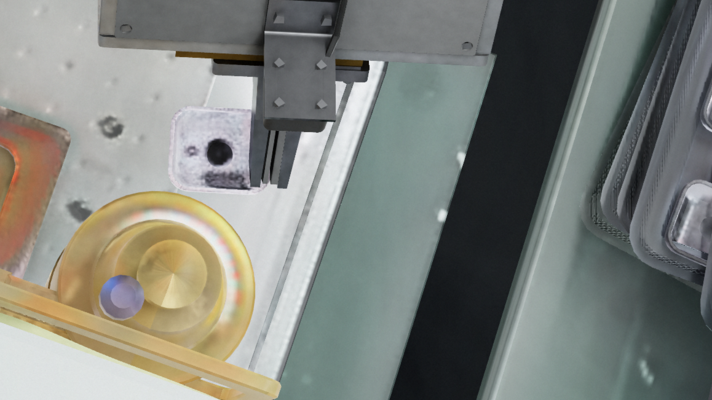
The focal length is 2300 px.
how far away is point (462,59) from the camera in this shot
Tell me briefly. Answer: 888 mm from the camera.
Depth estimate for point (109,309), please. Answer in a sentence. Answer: It's 719 mm away.
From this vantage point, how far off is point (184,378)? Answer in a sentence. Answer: It's 775 mm away.
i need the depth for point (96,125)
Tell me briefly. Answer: Approximately 998 mm.
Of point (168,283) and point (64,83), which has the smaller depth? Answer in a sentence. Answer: Point (168,283) is the nearer one.
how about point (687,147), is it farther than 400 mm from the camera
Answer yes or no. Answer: Yes.
